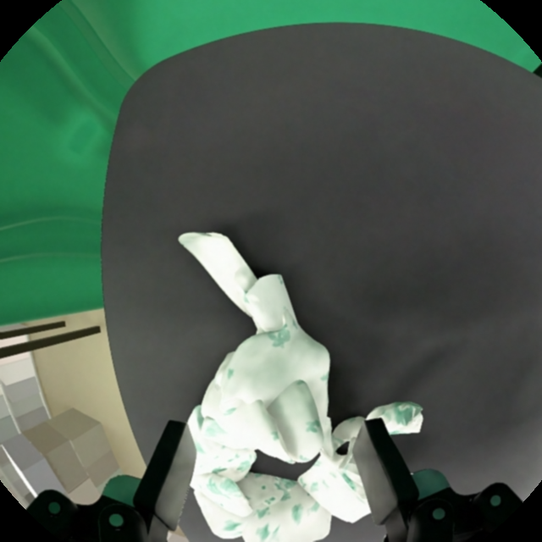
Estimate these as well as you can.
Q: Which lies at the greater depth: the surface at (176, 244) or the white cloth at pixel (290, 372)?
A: The surface at (176, 244), it's more distant.
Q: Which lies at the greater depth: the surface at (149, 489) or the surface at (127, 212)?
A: The surface at (127, 212) lies farther out.
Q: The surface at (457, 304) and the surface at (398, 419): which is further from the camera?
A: The surface at (457, 304) is the farther one.
